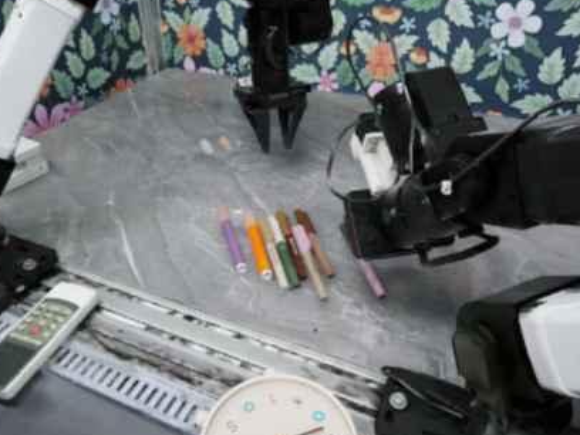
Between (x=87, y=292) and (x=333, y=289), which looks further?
(x=333, y=289)

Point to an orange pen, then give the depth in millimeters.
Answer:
(266, 266), 600 millimeters

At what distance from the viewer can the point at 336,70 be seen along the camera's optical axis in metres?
1.127

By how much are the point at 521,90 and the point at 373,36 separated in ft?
1.063

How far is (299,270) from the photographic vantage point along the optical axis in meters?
0.604

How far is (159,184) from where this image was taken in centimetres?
78.4

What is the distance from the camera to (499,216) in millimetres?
310

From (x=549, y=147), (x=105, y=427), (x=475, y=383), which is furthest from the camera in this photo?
(x=105, y=427)

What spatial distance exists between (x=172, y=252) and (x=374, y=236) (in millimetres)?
294

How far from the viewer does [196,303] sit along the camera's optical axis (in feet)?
1.871

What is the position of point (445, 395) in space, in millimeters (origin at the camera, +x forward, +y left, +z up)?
(446, -136, -155)

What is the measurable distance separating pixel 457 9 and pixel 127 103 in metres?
0.720

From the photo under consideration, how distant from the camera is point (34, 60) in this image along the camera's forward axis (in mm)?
512

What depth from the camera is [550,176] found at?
27.2 cm

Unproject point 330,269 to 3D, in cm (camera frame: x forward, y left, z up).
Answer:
(60.5, -4.9, -6.2)

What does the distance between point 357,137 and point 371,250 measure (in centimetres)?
12.8

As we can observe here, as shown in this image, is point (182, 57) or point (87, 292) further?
point (182, 57)

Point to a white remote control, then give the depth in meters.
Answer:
[51, 326], 0.506 meters

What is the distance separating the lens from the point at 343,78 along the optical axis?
1131 millimetres
